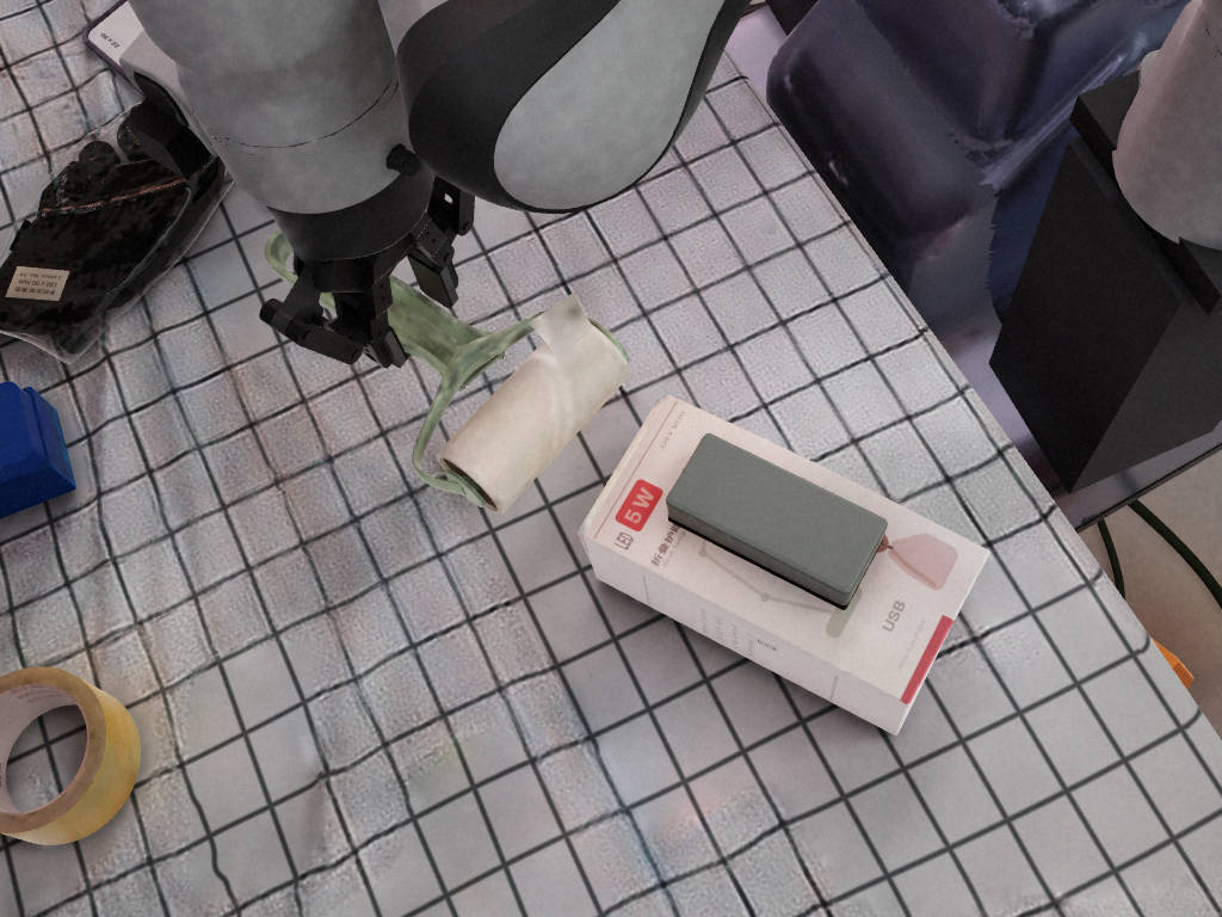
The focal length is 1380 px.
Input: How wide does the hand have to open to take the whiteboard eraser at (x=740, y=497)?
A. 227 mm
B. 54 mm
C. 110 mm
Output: B. 54 mm
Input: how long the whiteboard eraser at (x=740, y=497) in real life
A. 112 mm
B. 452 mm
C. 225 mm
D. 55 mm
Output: A. 112 mm
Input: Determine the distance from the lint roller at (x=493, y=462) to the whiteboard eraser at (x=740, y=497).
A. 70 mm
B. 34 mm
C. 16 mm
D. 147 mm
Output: D. 147 mm
